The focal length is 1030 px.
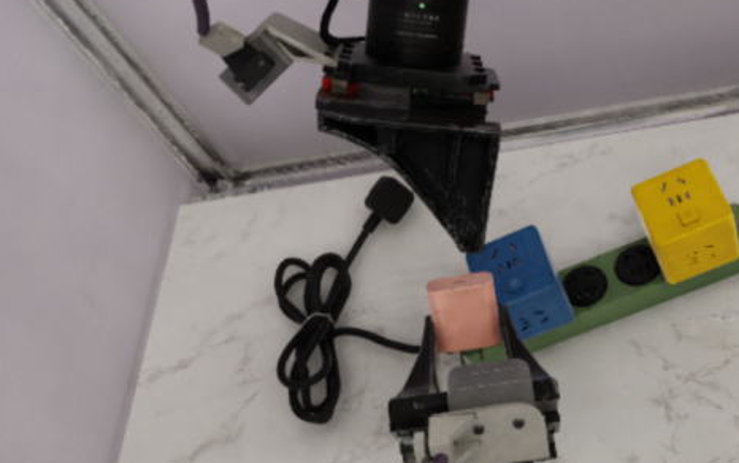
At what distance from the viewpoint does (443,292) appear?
64.1cm

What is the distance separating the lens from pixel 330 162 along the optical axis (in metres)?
1.09

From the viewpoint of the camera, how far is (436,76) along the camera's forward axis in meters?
0.57

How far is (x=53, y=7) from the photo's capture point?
93.8 cm

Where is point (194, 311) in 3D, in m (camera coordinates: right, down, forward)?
(-0.166, 0.077, 0.996)

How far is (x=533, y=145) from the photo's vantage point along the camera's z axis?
38.79 inches

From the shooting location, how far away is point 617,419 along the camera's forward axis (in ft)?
2.51

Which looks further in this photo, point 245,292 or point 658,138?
point 245,292

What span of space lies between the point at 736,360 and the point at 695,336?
0.04 meters

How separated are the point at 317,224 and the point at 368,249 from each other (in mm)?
68

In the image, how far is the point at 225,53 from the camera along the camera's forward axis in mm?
584

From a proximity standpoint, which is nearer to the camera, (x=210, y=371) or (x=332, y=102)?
(x=332, y=102)

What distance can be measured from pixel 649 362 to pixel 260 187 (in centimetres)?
46.3

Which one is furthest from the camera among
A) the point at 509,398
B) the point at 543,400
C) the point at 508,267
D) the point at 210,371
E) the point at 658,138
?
the point at 210,371

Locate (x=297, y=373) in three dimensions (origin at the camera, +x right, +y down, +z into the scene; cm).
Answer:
(-5.9, 11.8, 85.9)

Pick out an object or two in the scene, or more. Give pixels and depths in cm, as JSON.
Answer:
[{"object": "yellow cube socket", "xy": [673, 198], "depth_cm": 74.2}, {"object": "bundled black cable", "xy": [381, 198], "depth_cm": 93.2}, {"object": "pink plug", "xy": [457, 317], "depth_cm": 64.5}]

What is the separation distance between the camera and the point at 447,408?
1.652 feet

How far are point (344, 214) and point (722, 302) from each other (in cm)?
36.8
